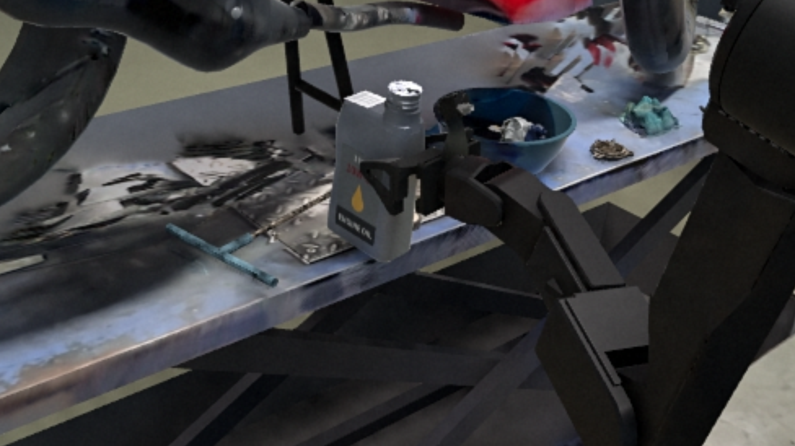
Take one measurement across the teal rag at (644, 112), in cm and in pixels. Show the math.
True size ≈ 8.9 cm
Edges: (627, 104), (672, 126)
Size in the image = √((672 − 627)² + (126 − 104)²) = 50 px
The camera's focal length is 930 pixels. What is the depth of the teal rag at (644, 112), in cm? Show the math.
Depth = focal length × true size ÷ size in the image = 930 × 8.9 ÷ 50 = 165.5 cm
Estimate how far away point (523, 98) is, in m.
1.54
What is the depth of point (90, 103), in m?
1.12
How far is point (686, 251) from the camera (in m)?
0.74
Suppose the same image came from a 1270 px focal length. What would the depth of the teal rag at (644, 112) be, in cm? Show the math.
Depth = focal length × true size ÷ size in the image = 1270 × 8.9 ÷ 50 = 226.1 cm
